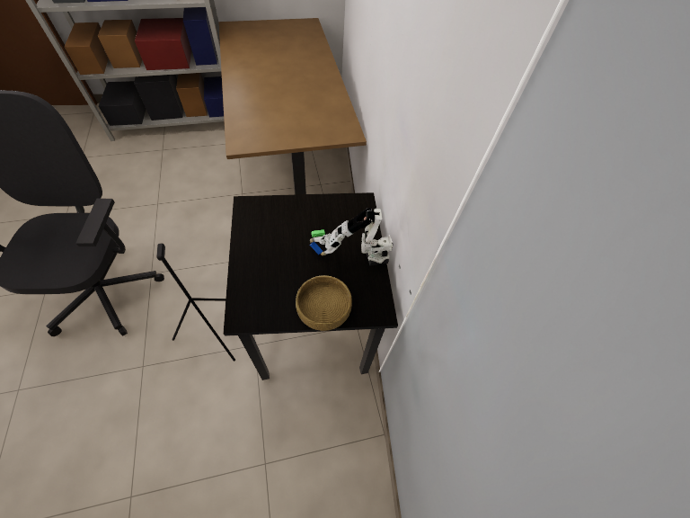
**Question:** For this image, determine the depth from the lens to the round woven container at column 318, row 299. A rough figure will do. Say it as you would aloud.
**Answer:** one hundred thirty-four centimetres

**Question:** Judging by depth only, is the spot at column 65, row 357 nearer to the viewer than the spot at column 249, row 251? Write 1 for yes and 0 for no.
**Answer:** 0

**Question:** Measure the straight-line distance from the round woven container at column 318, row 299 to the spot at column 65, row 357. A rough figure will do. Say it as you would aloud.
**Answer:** one hundred fifty-eight centimetres

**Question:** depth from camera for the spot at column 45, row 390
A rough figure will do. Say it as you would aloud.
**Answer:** one hundred eighty centimetres

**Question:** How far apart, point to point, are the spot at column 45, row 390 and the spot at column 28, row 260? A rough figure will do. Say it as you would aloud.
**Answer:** sixty-nine centimetres

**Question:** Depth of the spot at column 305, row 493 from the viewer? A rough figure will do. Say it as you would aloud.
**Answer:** one hundred sixty-two centimetres

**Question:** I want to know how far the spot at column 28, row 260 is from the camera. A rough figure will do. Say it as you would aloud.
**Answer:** one hundred sixty-seven centimetres

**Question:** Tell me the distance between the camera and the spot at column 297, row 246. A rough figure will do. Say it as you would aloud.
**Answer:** one hundred forty-seven centimetres

